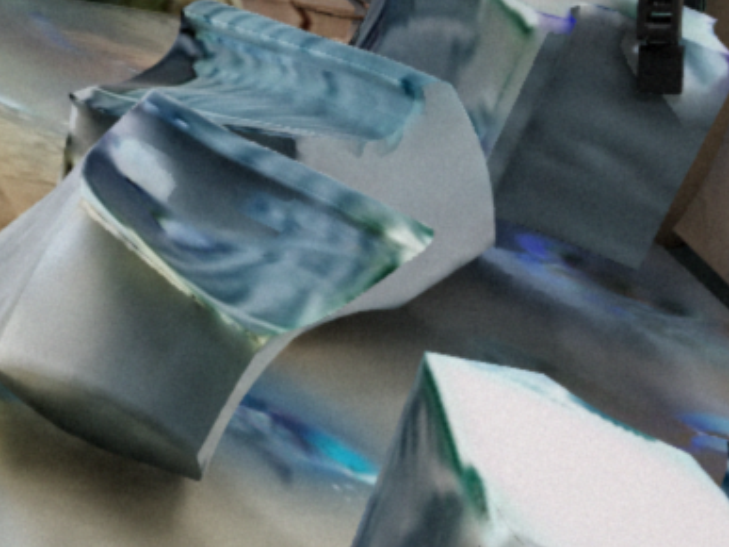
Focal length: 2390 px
Operator: How far off is the spot at pixel (667, 6) from whoever took this picture? Answer in cm. Use a full sentence.
Robot: The camera is separated from the spot at pixel (667, 6) by 95.9 cm.
Operator: What's the distance to the spot at pixel (454, 502) from the camera position? Answer in cm. Use a full sentence.
Robot: From the lens, the spot at pixel (454, 502) is about 62.1 cm away.
Operator: Which has the larger distance to the camera, the spot at pixel (136, 361) or the spot at pixel (345, 85)? Use a full sentence.
Robot: Of the spot at pixel (136, 361) and the spot at pixel (345, 85), the more distant from the viewpoint is the spot at pixel (345, 85).
Operator: Length of the straight line joining the spot at pixel (667, 6) and the spot at pixel (136, 361)? Answer in cm. Use a full sentence.
Robot: The vector from the spot at pixel (667, 6) to the spot at pixel (136, 361) has a length of 33.4 cm.
Operator: Judge whether the spot at pixel (500, 370) lies more than 90 cm away from the camera. Yes or no?
Robot: no
Operator: Is the spot at pixel (464, 187) more distant from the camera than 200 cm? Yes or no?
Robot: no
Operator: What's the range from the camera to the spot at pixel (690, 142)? Answer in cm. Use a full sentence.
Robot: The camera sees the spot at pixel (690, 142) at a depth of 98.8 cm.
